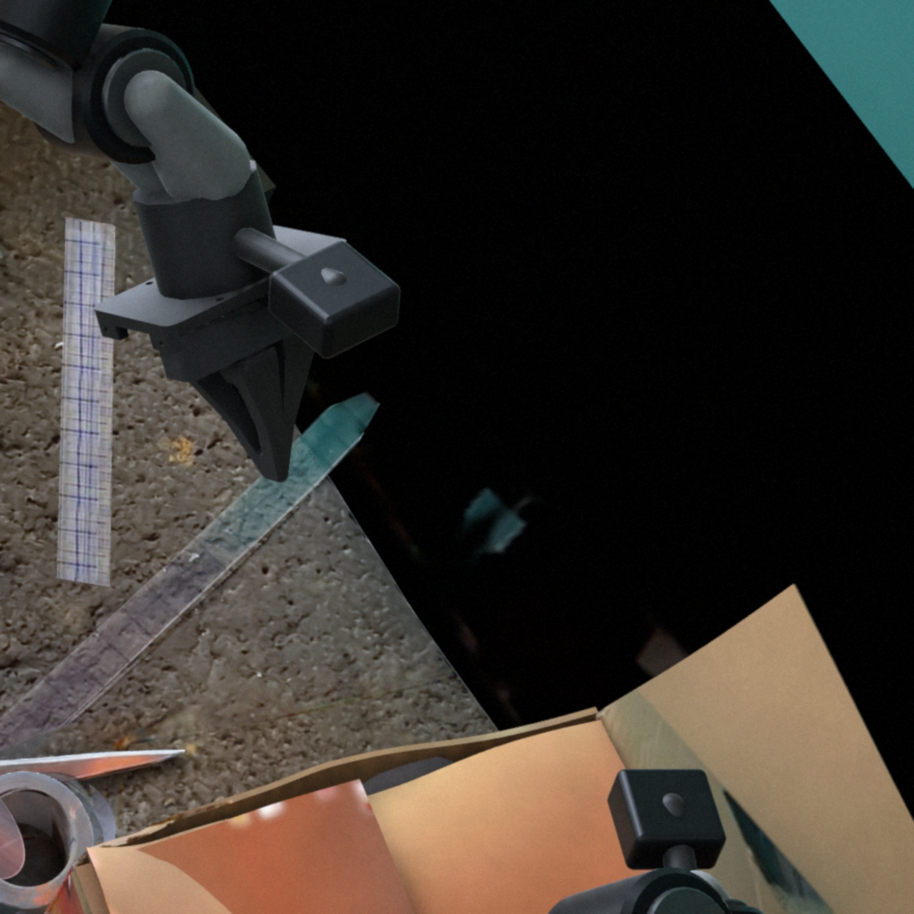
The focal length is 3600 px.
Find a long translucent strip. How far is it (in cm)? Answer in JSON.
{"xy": [250, 515], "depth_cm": 193.8}
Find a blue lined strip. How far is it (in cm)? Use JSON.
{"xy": [87, 396], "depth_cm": 194.5}
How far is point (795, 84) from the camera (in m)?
2.47
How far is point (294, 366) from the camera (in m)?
1.60
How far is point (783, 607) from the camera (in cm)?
180.0
